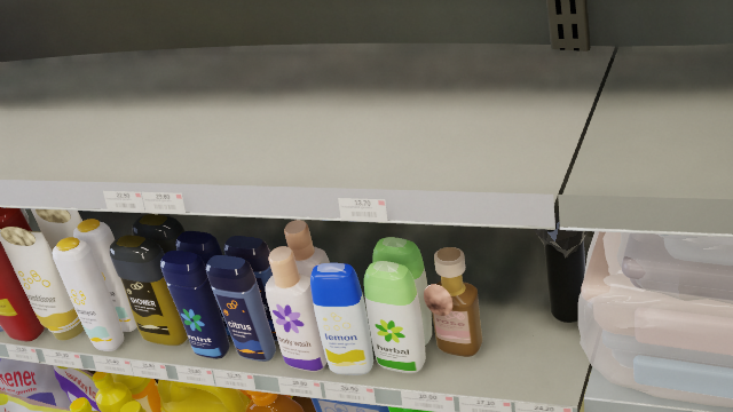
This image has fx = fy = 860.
depth from camera for the slim white shampoo bottle at pixel 72,271
a. 41.4 inches
b. 150.2 inches
c. 21.7 inches
d. 78.8 inches

a

In this image, is the navy bottle at pixel 206,342 over 20 inches away from the camera?
a. Yes
b. No

a

Depth to the spot at 426,182, please.
a. 32.1 inches
b. 10.4 inches
c. 18.3 inches
d. 5.9 inches

a

In this picture, how far from the camera is the spot at 209,207?
a. 65.1 inches
b. 18.1 inches
c. 34.4 inches

c

How far apart, point to point, are the navy bottle at pixel 206,342 and the slim white shampoo bottle at pixel 72,271?
a. 4.2 inches
b. 2.4 inches
c. 7.3 inches

c

Depth reading at the spot at 557,84?
a. 13.1 inches
b. 36.2 inches
c. 21.8 inches

b

Camera-to-spot at 512,319 range?
a. 75.7 inches
b. 21.7 inches
c. 40.6 inches

c

